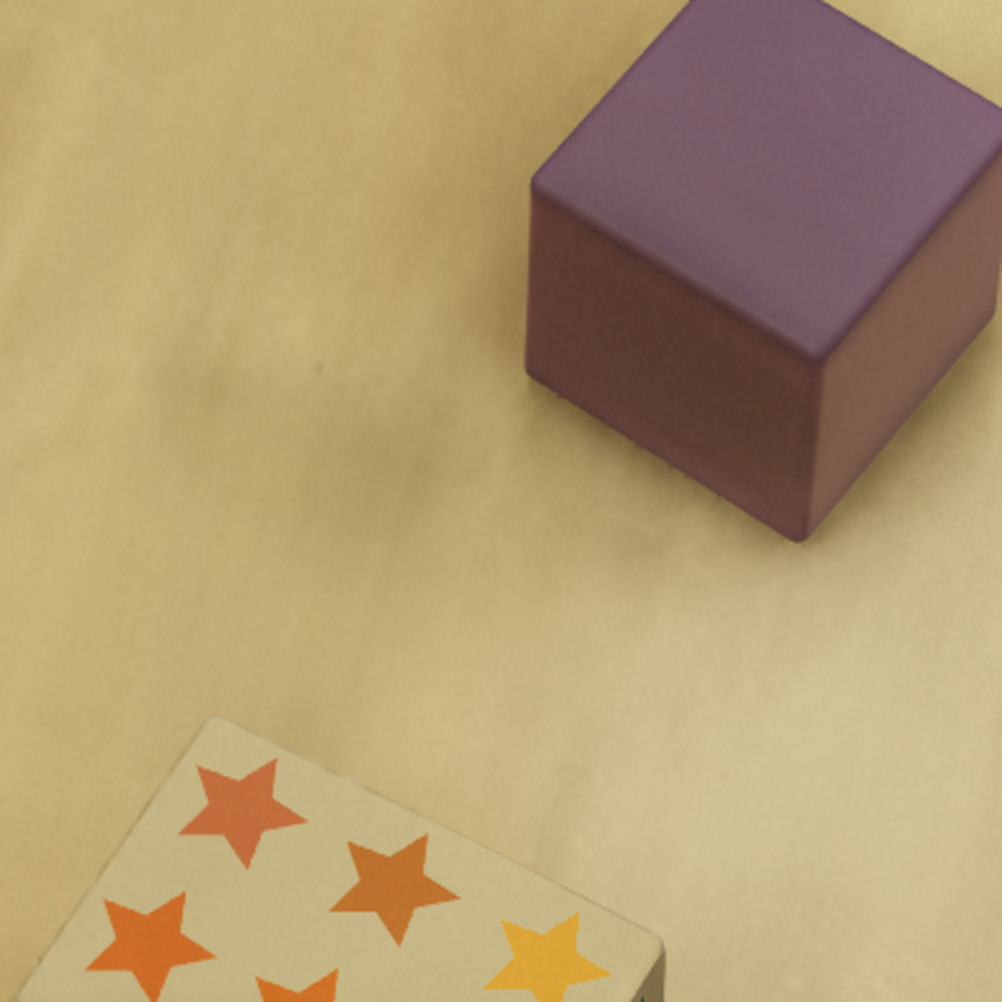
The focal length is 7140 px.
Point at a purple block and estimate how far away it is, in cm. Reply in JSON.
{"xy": [872, 204], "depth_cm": 50.3}
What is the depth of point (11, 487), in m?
0.517
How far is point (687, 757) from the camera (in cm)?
50.6
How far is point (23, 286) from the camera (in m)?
0.527
